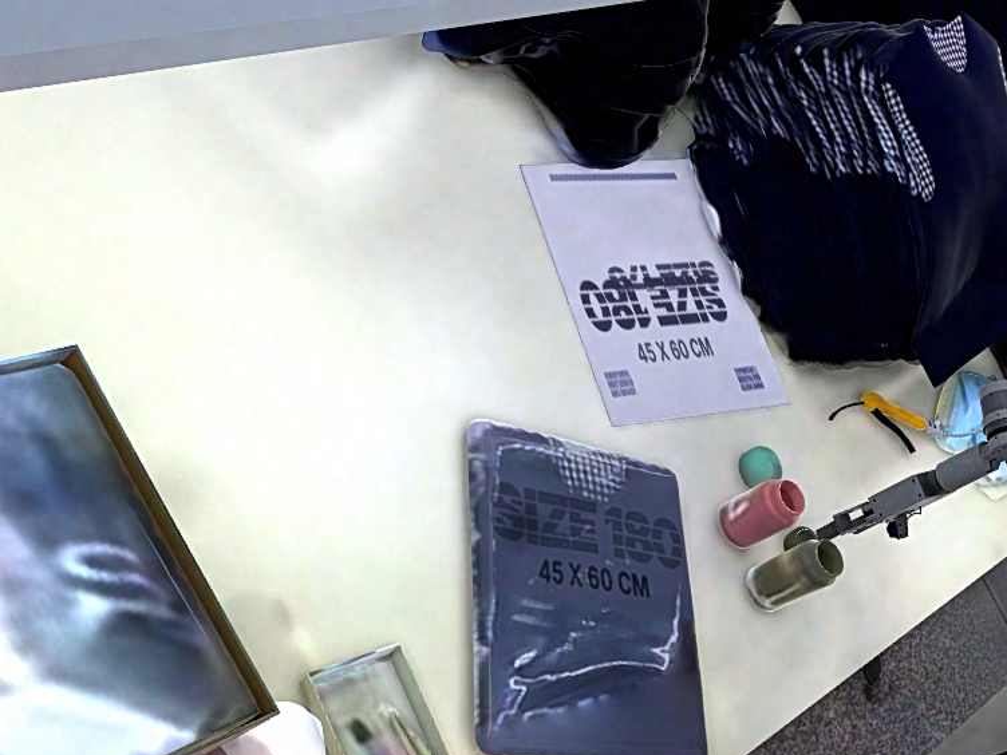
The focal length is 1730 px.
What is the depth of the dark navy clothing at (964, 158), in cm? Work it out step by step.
Actual size: about 56.9 cm
Opposite edges: (949, 22), (987, 347)
Size in the image = sqrt((987 - 949)^2 + (347 - 22)^2) = 327 px
Depth = focal length * actual size / size in the image = 1730 * 56.9 / 327 = 301.0 cm
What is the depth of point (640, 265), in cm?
276.2
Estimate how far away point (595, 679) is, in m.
2.303
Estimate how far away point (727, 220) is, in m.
2.914
